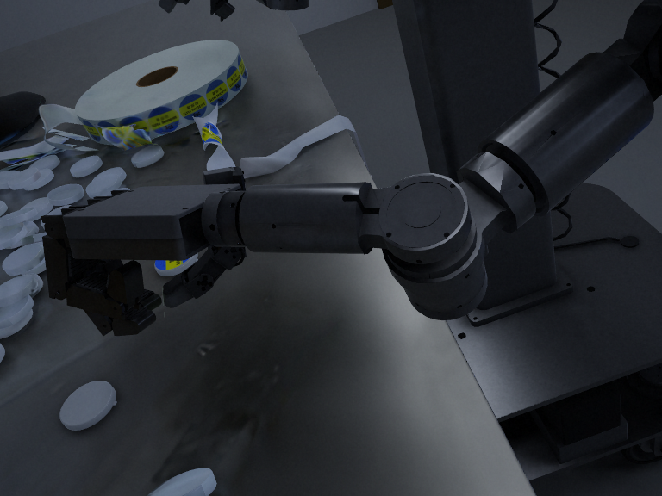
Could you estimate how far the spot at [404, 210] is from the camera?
About 41.1 centimetres from the camera.
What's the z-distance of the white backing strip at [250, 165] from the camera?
It's 85.0 centimetres away.
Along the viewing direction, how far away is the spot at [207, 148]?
Looks like 97.7 centimetres.
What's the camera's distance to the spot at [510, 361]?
It's roughly 89.6 centimetres from the lens.
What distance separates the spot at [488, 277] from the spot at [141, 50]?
approx 107.8 centimetres
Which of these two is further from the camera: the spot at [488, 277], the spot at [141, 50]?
The farther one is the spot at [141, 50].
